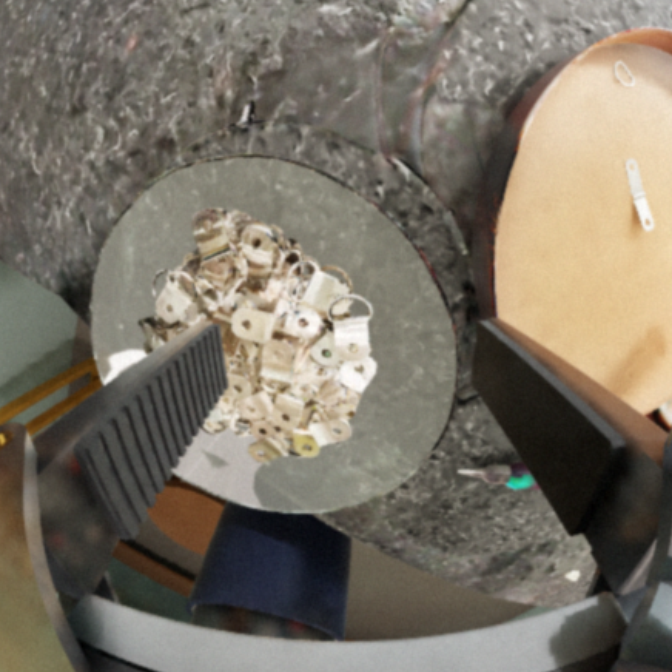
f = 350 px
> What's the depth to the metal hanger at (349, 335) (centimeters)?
~14.5 centimeters
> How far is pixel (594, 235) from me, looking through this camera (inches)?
~5.0 inches
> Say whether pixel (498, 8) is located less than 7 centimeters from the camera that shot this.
No
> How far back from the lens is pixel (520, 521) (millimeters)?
~218 millimeters
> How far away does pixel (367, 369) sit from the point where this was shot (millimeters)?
~152 millimeters
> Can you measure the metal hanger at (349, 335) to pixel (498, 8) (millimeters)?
~166 millimeters
